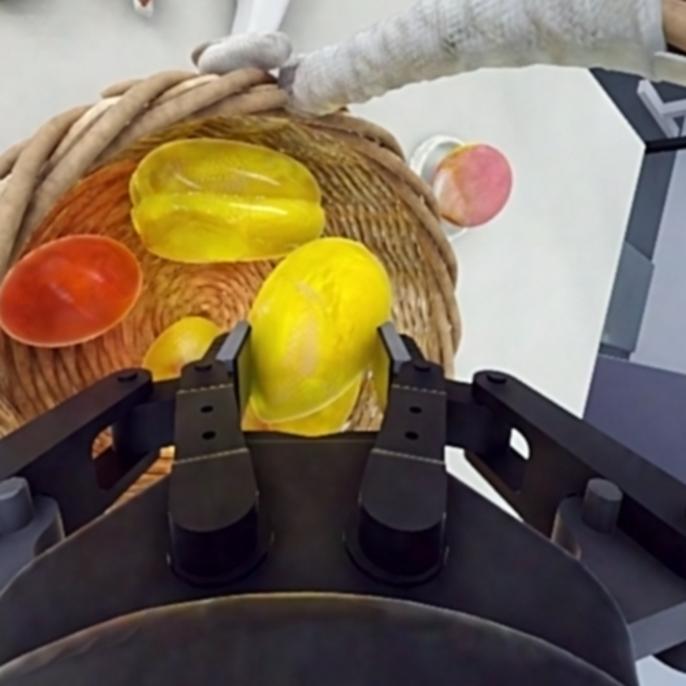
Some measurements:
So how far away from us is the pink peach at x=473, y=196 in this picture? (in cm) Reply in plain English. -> It's 27.6 cm away.
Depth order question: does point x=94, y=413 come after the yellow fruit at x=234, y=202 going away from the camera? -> No
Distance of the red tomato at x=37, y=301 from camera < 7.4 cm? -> No
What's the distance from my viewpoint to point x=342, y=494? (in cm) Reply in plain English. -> It's about 7.3 cm away.
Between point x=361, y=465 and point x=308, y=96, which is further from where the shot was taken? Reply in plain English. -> The farther one is point x=308, y=96.
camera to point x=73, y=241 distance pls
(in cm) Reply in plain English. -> Roughly 14.9 cm.
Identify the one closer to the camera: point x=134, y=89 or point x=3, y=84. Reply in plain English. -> That would be point x=134, y=89.
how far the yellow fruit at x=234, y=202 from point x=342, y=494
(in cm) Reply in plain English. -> Approximately 12.9 cm.
